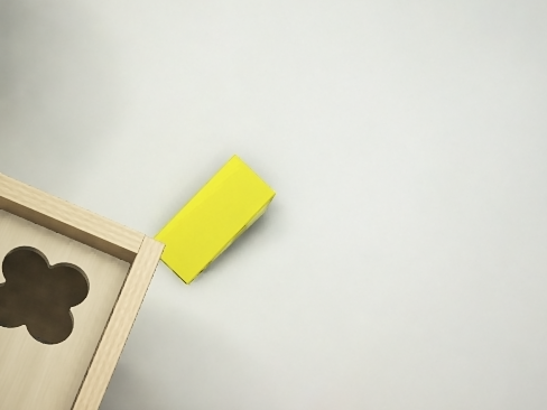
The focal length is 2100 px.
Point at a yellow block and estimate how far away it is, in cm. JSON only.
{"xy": [209, 212], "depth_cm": 104.7}
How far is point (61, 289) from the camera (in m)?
0.948
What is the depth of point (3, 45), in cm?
107.1
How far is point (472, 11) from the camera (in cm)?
115.9
